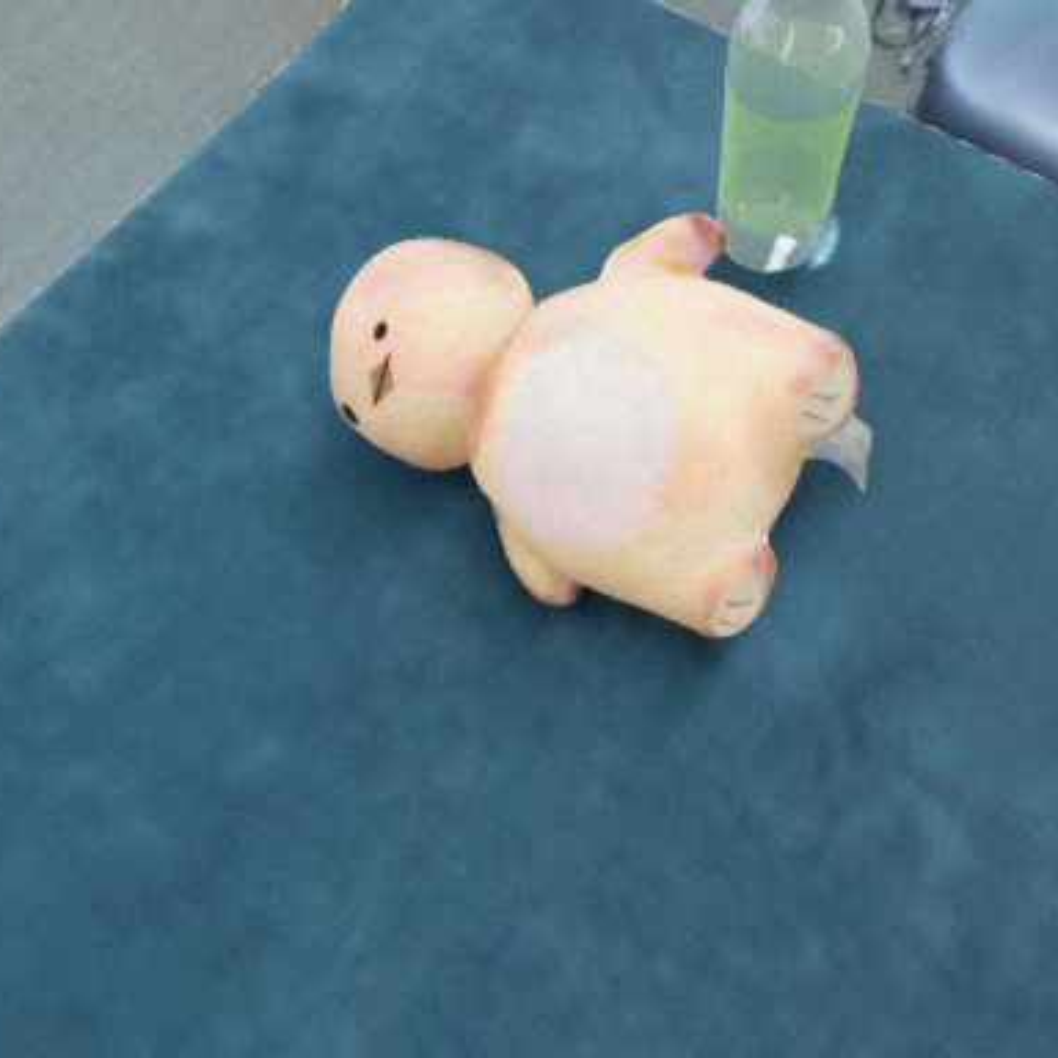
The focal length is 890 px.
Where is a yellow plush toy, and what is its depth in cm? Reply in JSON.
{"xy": [687, 447], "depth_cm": 29.3}
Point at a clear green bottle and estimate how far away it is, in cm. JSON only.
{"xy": [770, 161], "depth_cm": 36.9}
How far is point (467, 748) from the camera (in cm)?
36.7
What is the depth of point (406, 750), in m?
0.368
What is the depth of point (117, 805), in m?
0.367
